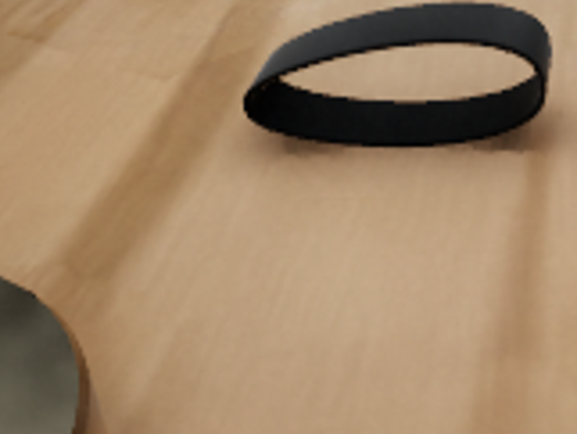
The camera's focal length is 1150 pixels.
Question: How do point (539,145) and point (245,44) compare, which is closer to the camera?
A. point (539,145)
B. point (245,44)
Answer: A

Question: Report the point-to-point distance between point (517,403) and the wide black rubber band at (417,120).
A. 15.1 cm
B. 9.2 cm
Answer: B

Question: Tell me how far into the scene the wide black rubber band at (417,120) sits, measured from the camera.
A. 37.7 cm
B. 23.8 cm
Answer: B

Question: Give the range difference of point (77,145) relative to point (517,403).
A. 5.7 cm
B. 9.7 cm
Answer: B

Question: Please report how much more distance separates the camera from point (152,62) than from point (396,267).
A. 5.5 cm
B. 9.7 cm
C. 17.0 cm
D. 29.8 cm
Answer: B

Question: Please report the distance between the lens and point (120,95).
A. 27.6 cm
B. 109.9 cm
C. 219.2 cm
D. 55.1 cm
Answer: A

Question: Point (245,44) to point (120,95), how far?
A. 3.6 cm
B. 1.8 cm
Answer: A

